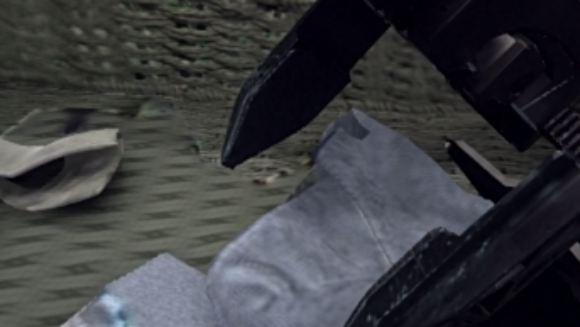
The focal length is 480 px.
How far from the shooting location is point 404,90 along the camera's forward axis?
10.73 inches

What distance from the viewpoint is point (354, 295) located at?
15.8 cm

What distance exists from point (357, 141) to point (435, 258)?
0.287 feet

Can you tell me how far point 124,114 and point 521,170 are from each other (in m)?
0.217

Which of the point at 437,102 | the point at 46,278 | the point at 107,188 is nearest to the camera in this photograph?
the point at 46,278

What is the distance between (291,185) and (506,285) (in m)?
0.145

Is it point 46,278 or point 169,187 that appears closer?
point 46,278

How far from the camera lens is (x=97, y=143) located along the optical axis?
0.215m

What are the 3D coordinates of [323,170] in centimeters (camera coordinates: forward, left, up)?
(18.7, -1.3, -0.3)

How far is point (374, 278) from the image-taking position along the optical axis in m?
0.161

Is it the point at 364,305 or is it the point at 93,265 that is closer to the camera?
the point at 364,305

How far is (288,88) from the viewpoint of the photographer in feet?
0.527

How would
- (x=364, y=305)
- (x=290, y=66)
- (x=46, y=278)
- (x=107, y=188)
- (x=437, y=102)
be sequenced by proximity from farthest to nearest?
(x=437, y=102) > (x=107, y=188) > (x=46, y=278) > (x=290, y=66) > (x=364, y=305)

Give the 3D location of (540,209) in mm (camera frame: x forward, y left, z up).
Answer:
(91, -50, -9)

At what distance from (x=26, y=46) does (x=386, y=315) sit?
25.8 cm

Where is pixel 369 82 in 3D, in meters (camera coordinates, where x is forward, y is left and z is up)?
(0.270, -0.045, 0.046)

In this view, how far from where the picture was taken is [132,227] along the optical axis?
21.9cm

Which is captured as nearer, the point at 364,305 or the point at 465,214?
the point at 364,305

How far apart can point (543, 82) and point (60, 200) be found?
0.193m

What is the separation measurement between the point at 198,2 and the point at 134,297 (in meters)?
0.145

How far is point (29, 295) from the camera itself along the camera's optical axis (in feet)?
0.639

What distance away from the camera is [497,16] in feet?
0.307

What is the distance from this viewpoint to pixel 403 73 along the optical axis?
0.263 m
